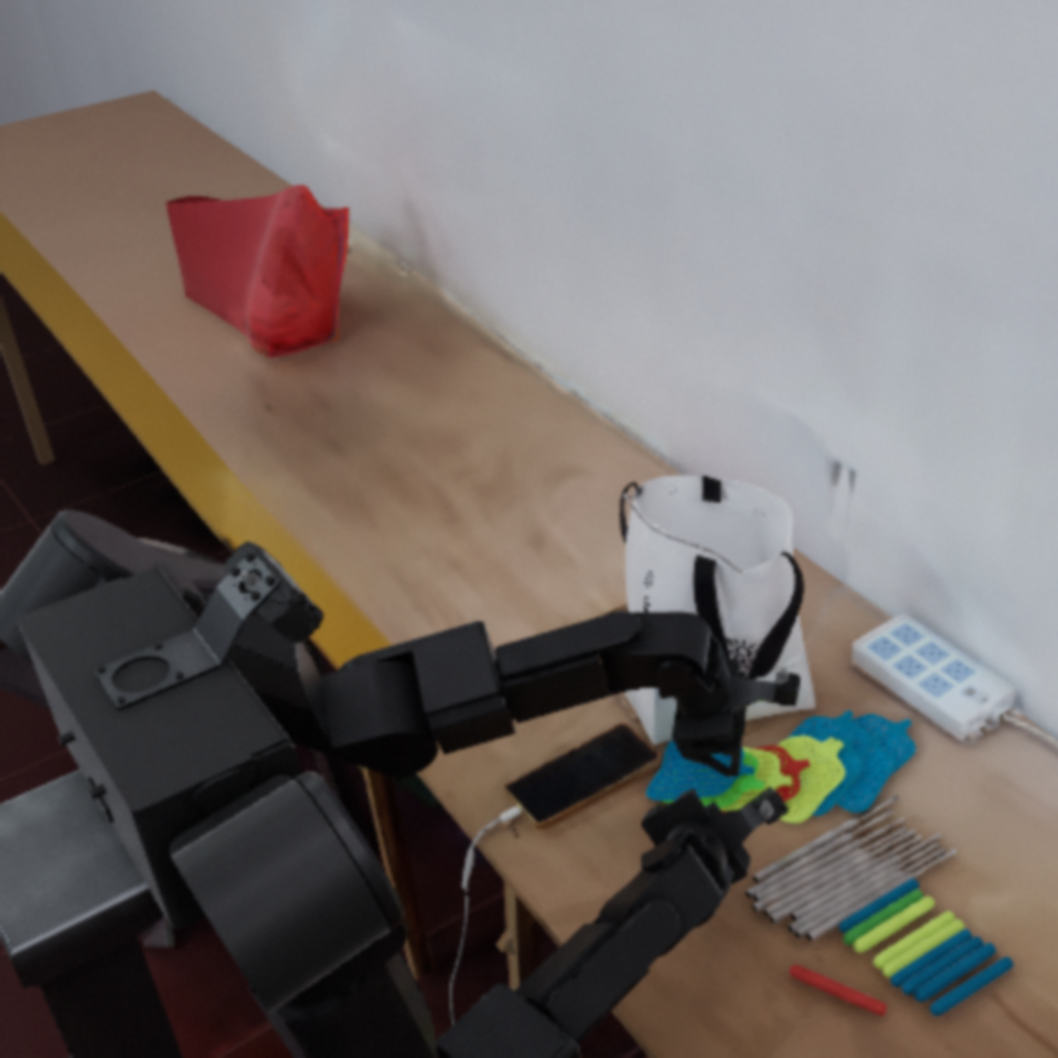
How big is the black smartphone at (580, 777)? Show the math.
Actual size ≈ 17.1 cm
Edges: (520, 810), (645, 742)
Size in pixels = sqrt((645 - 520)^2 + (810 - 742)^2) = 142 px
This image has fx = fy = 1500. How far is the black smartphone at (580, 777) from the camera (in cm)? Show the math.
Distance from the camera = focal length * actual size / size in pixels = 1500 * 17.1 / 142 = 180.6 cm
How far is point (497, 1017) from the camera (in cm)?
127.1
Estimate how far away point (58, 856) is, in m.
1.102
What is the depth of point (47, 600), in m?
1.197
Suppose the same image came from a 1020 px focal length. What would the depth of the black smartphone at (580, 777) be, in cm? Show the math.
Distance from the camera = focal length * actual size / size in pixels = 1020 * 17.1 / 142 = 122.8 cm
